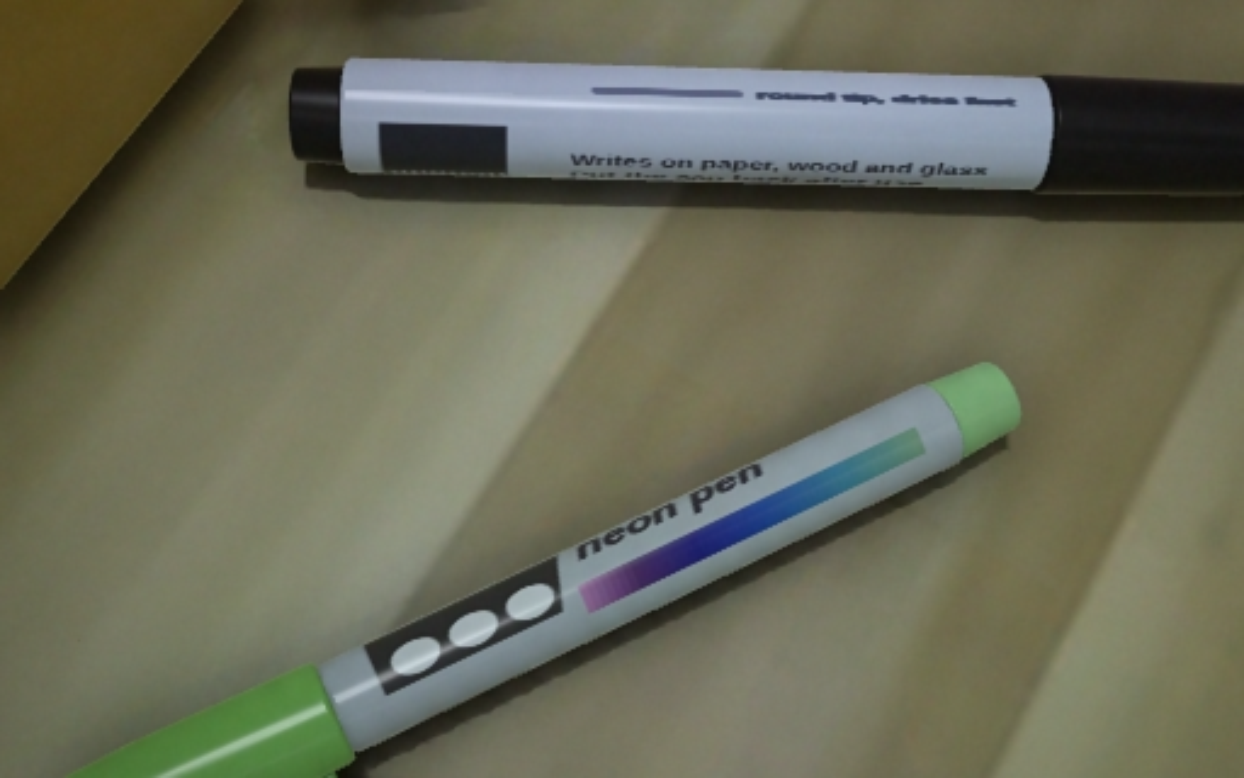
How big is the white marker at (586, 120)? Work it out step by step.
Actual size ≈ 10.6 cm
Opposite edges: (289, 113), (1051, 133)
Size in pixels = √((1051 - 289)² + (133 - 113)²) = 762 px
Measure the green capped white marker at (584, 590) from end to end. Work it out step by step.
Actual size ≈ 9.7 cm
Opposite edges: (335, 710), (1012, 386)
Size in pixels = √((1012 - 335)² + (710 - 386)²) = 751 px
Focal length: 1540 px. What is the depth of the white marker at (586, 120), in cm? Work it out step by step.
Depth = focal length × actual size / size in pixels = 1540 × 10.6 / 762 = 21.4 cm
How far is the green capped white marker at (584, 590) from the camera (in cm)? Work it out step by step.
Depth = focal length × actual size / size in pixels = 1540 × 9.7 / 751 = 19.9 cm
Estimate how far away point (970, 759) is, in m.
0.20
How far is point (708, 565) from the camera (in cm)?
19.6
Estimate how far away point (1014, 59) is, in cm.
23.9
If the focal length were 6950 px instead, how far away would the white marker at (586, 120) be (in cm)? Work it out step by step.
Depth = focal length × actual size / size in pixels = 6950 × 10.6 / 762 = 96.7 cm
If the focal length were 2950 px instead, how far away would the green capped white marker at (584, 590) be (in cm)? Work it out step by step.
Depth = focal length × actual size / size in pixels = 2950 × 9.7 / 751 = 38.1 cm
